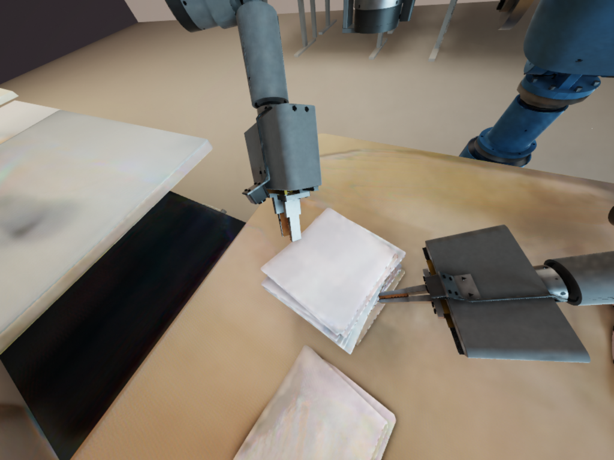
Prompt: In this picture, how far from the camera is the spot at pixel (x=584, y=78)? (Unit: m)
Response: 0.397

Prompt: Say which is nearer to the lens: the spot at pixel (x=433, y=230) or the spot at pixel (x=375, y=145).
Response: spot at pixel (x=433, y=230)

Prompt: Which sits further from the lens, the spot at pixel (x=482, y=179) or the spot at pixel (x=403, y=368)?
Response: spot at pixel (x=482, y=179)

Prompt: Tell me the distance from the viewpoint to the spot at pixel (x=372, y=120). (Unit: m)
Response: 1.768

Prompt: dist the spot at pixel (x=584, y=78) to the spot at pixel (x=482, y=179)? (Unit: m)
Response: 0.304

Prompt: Compute the norm of the vector from the spot at pixel (x=375, y=145) to the spot at pixel (x=372, y=120). (Unit: m)
Response: 1.572

